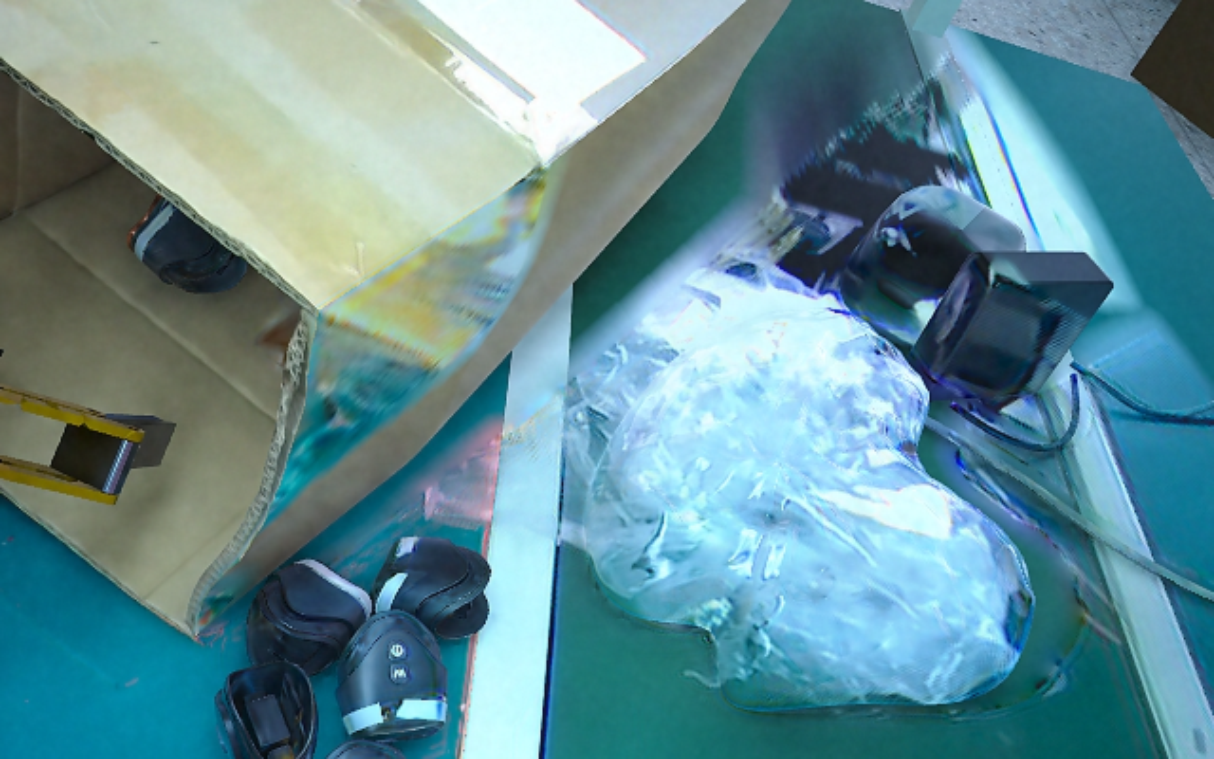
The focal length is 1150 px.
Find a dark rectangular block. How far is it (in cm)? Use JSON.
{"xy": [987, 306], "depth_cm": 83.4}
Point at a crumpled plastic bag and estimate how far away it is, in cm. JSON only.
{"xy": [805, 520], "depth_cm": 67.2}
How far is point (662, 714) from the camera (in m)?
0.635
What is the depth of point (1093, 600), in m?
0.802
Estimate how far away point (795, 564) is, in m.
0.658
